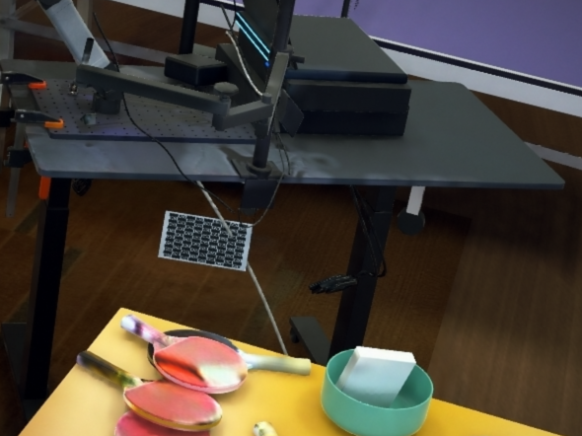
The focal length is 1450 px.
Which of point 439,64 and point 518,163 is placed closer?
point 518,163

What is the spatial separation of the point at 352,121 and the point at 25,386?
986 mm

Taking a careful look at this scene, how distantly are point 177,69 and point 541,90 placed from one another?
114.0 centimetres

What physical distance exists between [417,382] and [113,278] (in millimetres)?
1894

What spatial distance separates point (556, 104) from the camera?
4.008m

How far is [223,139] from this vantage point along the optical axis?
123.79 inches

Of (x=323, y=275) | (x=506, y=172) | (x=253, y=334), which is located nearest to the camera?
(x=506, y=172)

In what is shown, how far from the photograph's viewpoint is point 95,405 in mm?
2220

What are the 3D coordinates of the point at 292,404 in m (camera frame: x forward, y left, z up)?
(2.318, -0.002, -0.298)

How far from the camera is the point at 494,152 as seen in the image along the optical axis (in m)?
3.384

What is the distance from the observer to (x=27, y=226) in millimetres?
4302

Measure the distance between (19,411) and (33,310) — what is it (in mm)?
296

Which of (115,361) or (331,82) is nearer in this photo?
(115,361)

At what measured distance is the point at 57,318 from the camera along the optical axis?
3.877 meters

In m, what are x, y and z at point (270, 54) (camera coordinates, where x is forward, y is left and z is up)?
(2.928, 0.041, 0.329)

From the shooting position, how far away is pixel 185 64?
11.020 feet

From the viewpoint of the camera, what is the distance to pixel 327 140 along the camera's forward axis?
3.271 meters
